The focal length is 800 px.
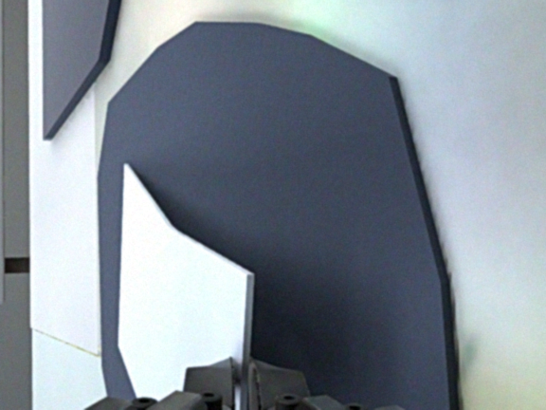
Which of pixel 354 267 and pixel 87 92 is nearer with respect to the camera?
pixel 354 267

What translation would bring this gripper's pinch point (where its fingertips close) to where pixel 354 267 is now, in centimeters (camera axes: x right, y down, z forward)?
(3.5, -2.6, 1.9)

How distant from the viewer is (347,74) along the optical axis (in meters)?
0.255

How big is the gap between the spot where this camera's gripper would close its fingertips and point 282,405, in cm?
7.3

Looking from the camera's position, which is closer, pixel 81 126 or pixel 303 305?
pixel 303 305

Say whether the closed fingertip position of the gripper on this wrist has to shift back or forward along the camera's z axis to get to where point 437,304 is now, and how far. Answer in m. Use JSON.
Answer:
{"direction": "back", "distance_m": 0.021}

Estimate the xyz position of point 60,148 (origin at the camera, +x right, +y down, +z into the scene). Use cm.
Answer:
(-21.7, -5.8, 80.8)

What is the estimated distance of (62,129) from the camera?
798 millimetres

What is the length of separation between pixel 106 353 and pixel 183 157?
0.229 m

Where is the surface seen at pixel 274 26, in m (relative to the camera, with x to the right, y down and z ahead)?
(0.001, -0.070, 0.314)

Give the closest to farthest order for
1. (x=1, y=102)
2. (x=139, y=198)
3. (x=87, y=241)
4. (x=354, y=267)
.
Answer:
1. (x=354, y=267)
2. (x=139, y=198)
3. (x=87, y=241)
4. (x=1, y=102)

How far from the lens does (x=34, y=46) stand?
100.0 centimetres

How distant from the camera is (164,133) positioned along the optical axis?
44.6 cm

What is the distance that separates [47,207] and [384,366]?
71.3 centimetres

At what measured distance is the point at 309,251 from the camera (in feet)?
0.915

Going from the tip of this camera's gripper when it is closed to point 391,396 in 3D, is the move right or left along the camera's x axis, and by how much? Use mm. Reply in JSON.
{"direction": "right", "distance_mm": 43}

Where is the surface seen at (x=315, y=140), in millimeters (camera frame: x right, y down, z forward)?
(14, -22, 275)

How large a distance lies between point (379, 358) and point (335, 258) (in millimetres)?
39

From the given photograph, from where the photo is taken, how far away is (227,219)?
0.354 m

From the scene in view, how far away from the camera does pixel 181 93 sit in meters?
0.417

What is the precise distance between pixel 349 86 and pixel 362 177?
30 millimetres

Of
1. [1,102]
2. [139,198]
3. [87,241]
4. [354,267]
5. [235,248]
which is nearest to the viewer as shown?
[354,267]

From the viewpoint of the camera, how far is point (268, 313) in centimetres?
31.1

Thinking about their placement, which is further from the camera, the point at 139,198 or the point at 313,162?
the point at 139,198

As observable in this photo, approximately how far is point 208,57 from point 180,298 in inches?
5.00

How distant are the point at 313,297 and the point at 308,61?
0.269 feet

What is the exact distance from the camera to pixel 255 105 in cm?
32.4
